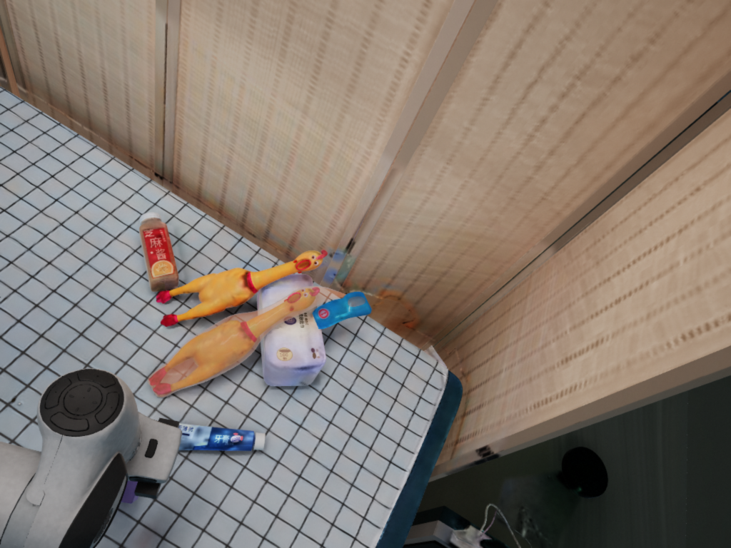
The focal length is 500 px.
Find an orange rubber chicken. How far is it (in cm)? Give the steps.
Location: (230, 292)
Endpoints: (237, 267), (248, 300)
Size in pixels = √((248 − 237)² + (300 − 267)²) = 35 px
Physical size ≈ 6.7 cm
Distance = focal length × physical size / size in pixels = 500 × 6.7 / 35 = 95.7 cm
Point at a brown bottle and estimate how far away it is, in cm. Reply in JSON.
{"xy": [155, 257], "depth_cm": 96.3}
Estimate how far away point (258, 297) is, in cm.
100.5
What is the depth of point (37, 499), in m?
0.439
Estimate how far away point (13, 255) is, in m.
0.929
